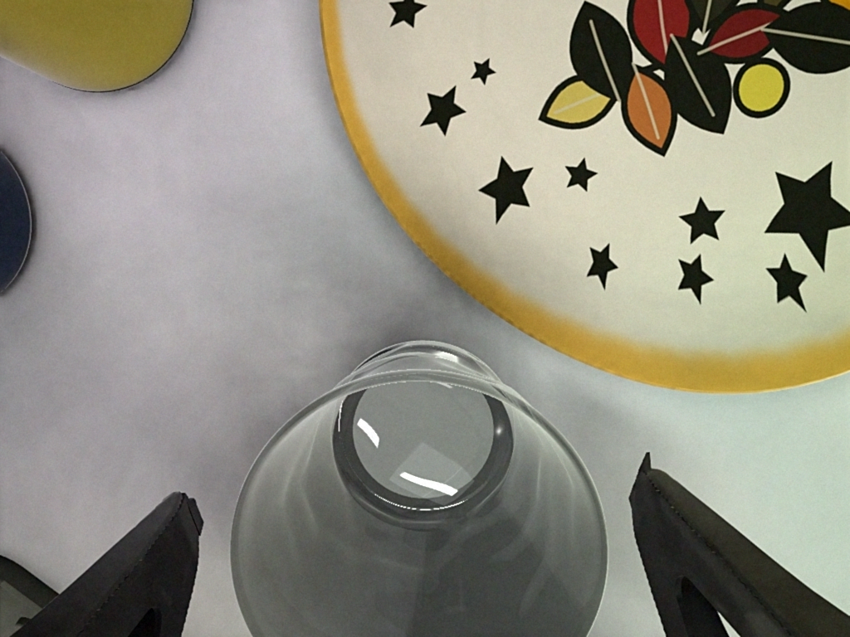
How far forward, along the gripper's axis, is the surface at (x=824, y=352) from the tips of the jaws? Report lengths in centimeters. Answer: ~4.4cm
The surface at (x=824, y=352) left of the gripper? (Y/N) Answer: N
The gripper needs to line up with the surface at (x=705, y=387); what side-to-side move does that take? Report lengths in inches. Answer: right by 3.2in
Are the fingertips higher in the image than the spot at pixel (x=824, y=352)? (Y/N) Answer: N
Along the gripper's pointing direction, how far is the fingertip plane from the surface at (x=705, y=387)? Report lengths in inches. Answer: ~1.5in
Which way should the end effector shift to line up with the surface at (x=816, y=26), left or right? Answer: right
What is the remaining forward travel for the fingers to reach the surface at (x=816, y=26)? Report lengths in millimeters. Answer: ~105mm
